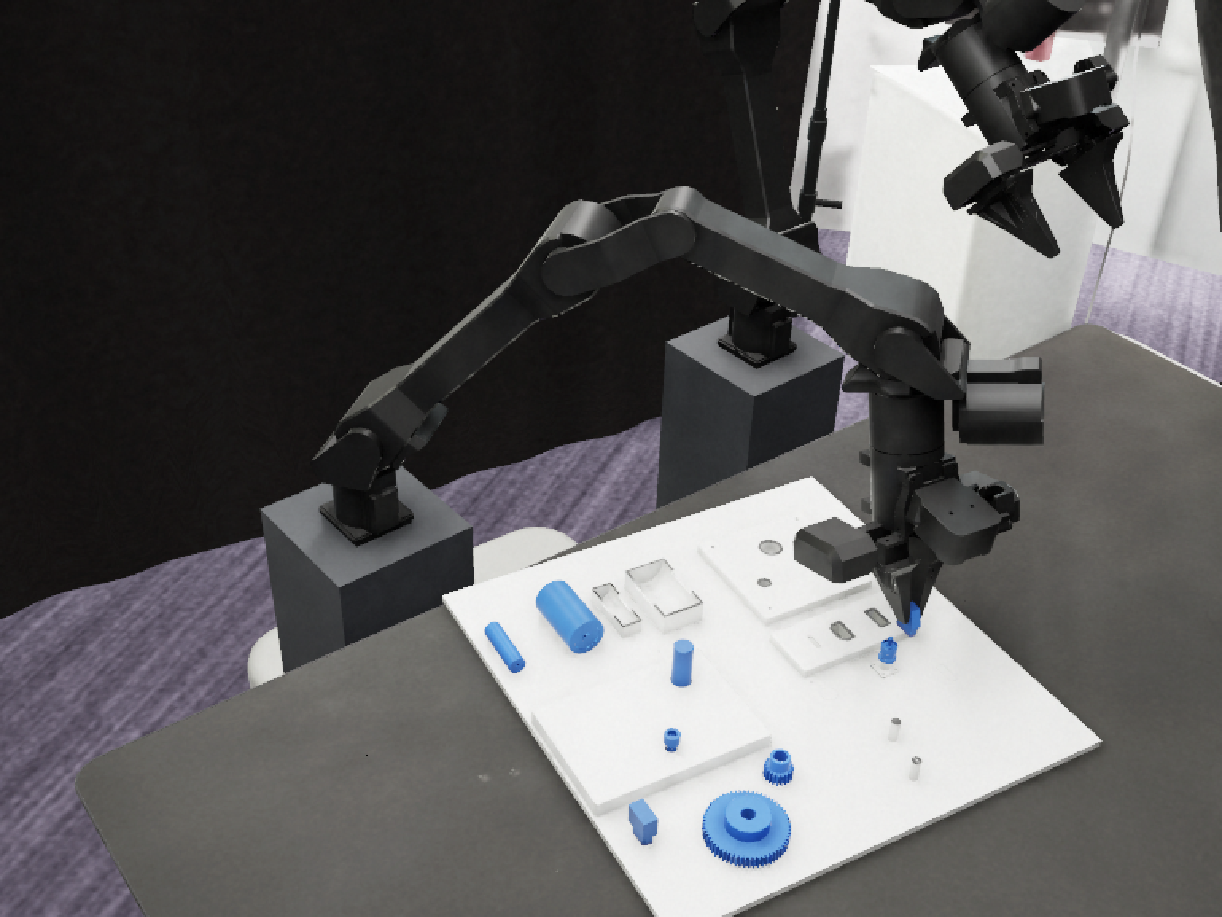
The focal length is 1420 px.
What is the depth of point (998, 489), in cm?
107.6
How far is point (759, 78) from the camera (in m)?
1.419
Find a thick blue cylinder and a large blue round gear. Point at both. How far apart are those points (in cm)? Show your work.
Thick blue cylinder: at (552, 607), depth: about 115.7 cm
Large blue round gear: at (748, 841), depth: about 98.8 cm
Difference across the image: about 20.4 cm
Depth difference = 115.7 - 98.8 = 16.9 cm
Total distance = sqrt(difference across the image^2 + depth difference^2) = sqrt(20.4^2 + 16.9^2) = 26.5 cm
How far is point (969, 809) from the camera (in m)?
1.040
